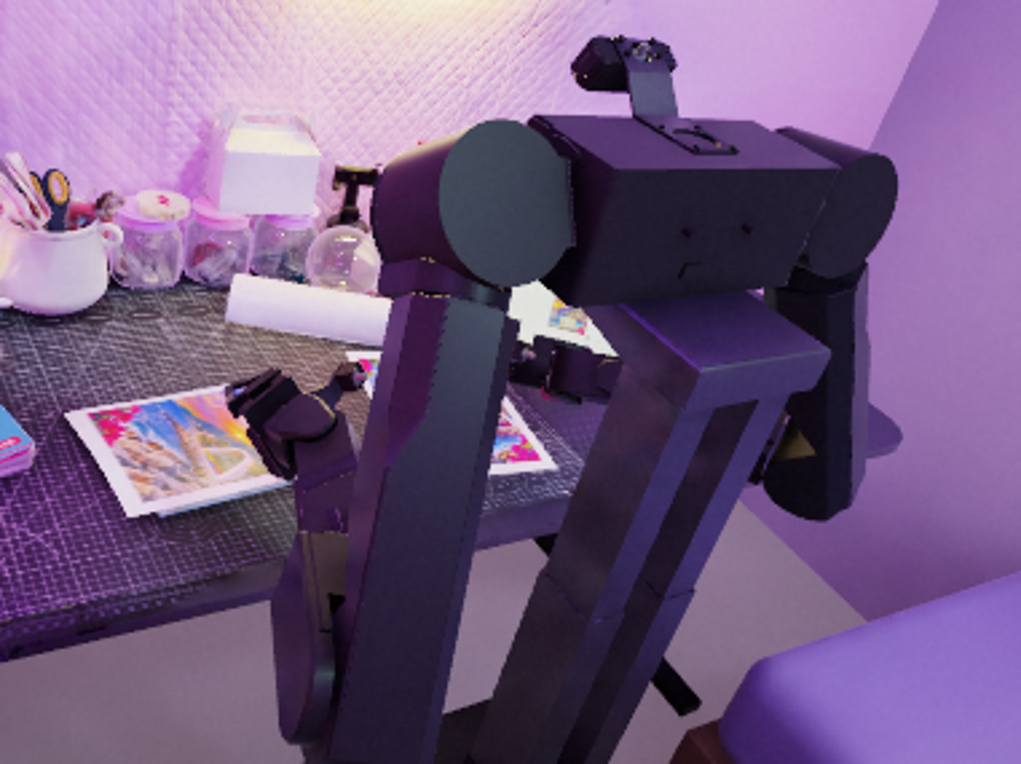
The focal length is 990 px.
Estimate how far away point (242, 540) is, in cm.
110.2
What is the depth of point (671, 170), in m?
0.742
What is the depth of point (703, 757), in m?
1.622
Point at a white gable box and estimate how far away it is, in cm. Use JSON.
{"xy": [269, 183], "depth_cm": 152.0}
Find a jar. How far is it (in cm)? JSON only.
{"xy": [146, 253], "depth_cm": 146.5}
